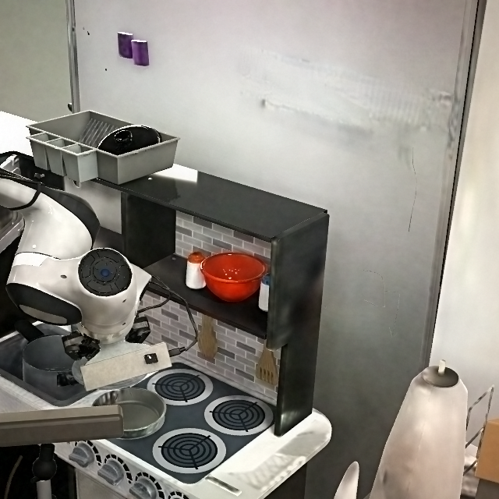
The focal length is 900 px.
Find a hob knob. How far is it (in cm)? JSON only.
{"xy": [109, 472], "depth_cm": 146.3}
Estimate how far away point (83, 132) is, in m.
1.658
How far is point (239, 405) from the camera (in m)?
1.559
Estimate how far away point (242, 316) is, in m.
1.422
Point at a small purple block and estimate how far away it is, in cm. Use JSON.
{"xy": [139, 46], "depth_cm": 191.2}
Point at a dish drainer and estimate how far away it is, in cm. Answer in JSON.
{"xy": [74, 146], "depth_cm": 148.3}
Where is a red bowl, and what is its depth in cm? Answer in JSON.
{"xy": [238, 283], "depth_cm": 141.4}
